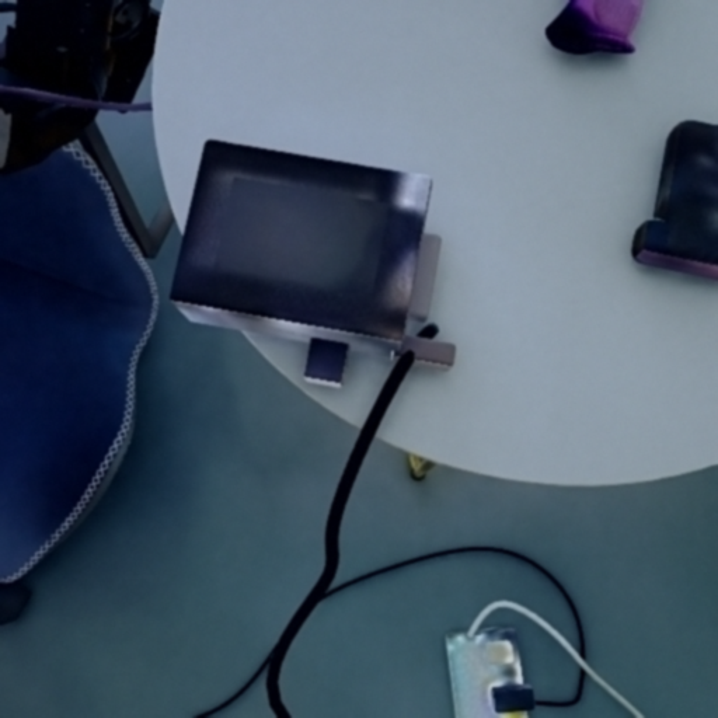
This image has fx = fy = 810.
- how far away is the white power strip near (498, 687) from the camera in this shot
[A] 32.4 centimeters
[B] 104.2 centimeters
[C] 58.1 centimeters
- B
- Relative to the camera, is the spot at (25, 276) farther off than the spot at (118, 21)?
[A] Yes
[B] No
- A
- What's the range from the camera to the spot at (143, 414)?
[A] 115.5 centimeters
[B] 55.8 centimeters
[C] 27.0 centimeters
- A
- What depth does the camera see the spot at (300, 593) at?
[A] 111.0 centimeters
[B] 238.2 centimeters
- A
